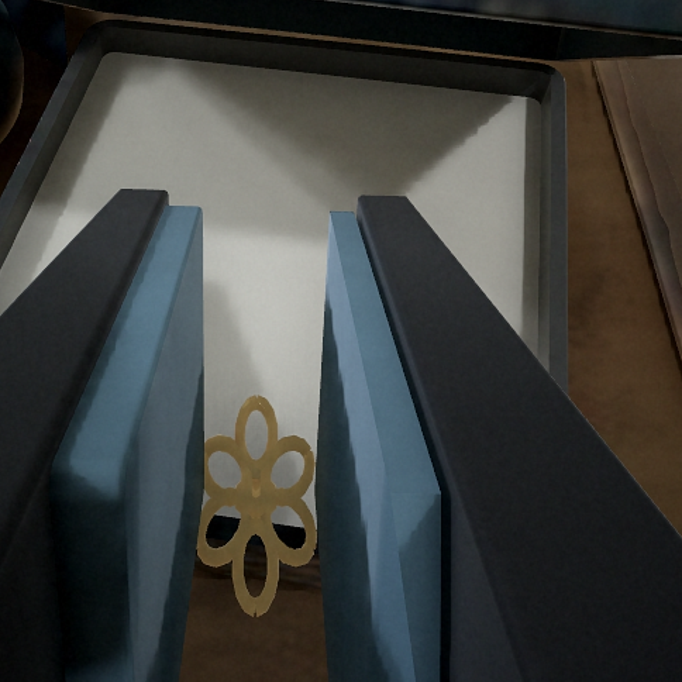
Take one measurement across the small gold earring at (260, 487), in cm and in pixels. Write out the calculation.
Actual size ≈ 2.0 cm
Edge pixels: (250, 615), (267, 401)
Apparent size = √((267 - 250)² + (615 - 401)²) = 215 px
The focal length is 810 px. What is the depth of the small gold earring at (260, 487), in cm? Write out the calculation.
Distance = focal length · actual size / apparent size = 810 · 2.0 / 215 = 7.5 cm
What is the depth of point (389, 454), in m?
0.03
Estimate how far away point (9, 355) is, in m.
0.04
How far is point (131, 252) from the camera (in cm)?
5.3
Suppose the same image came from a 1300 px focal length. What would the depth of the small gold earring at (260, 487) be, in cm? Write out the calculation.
Distance = focal length · actual size / apparent size = 1300 · 2.0 / 215 = 12.1 cm
